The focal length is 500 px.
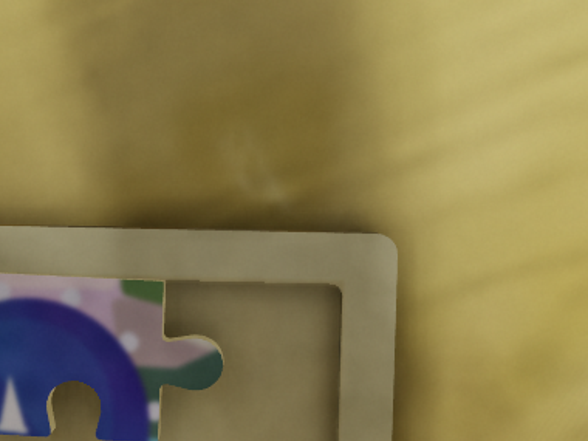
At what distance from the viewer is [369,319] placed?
86 mm

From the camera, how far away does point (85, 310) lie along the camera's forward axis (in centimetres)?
8.1

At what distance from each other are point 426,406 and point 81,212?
0.231 ft

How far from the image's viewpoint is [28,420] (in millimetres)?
81

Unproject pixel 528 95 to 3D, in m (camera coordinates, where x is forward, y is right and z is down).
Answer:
(0.091, 0.040, -0.022)

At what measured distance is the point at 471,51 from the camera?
9.0cm

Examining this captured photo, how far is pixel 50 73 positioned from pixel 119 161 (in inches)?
0.78

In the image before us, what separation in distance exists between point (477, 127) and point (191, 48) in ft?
0.170

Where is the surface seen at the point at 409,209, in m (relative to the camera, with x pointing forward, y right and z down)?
(0.090, 0.019, -0.002)

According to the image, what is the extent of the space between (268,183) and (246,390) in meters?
0.036

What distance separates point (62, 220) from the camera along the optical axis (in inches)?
3.32

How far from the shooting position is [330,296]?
87mm

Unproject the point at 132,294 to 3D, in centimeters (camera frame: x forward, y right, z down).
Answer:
(8.1, -2.8, 1.3)

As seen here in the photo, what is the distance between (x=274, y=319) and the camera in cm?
8.7

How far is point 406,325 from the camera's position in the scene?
0.301ft

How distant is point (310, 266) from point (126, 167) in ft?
0.120

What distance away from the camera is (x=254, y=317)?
0.283 ft

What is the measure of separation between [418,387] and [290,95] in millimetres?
57
